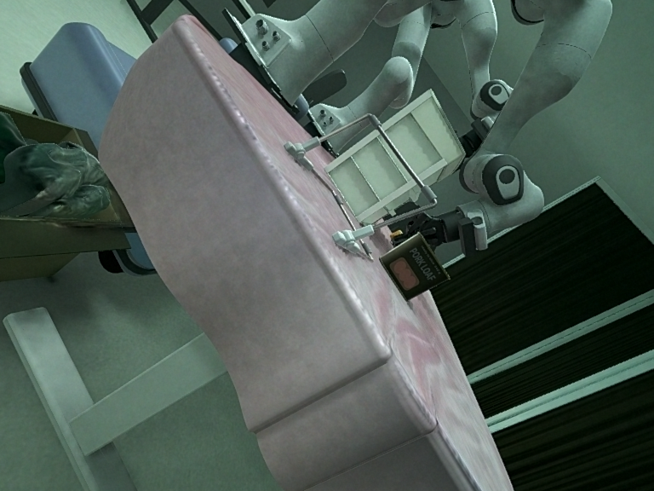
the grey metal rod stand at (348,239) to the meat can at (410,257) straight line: 23.0 centimetres
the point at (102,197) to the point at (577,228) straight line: 199.4 centimetres
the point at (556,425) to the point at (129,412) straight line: 118.3 centimetres
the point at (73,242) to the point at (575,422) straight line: 140.2 centimetres
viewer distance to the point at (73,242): 58.0 centimetres
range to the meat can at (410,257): 51.5 centimetres
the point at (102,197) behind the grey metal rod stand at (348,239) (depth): 33.0 centimetres
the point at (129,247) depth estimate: 68.6 centimetres
